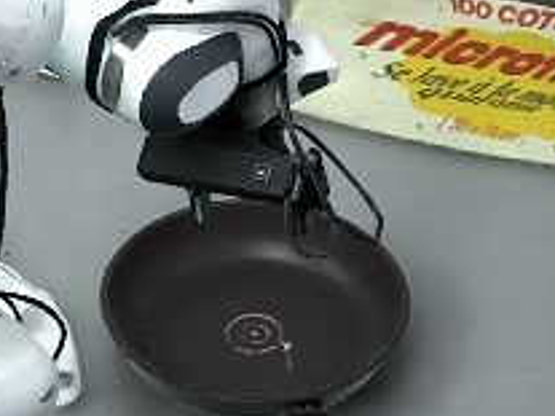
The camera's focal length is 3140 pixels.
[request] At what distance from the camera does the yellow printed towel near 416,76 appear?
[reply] approx. 3.56 metres
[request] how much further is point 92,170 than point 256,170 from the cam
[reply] approx. 0.74 metres
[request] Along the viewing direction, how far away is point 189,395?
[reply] approx. 3.08 metres
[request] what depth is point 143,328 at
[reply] approx. 3.22 metres
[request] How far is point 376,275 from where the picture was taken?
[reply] approx. 3.25 metres
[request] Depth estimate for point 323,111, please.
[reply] approx. 3.50 metres
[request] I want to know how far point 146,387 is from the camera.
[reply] approx. 3.15 metres
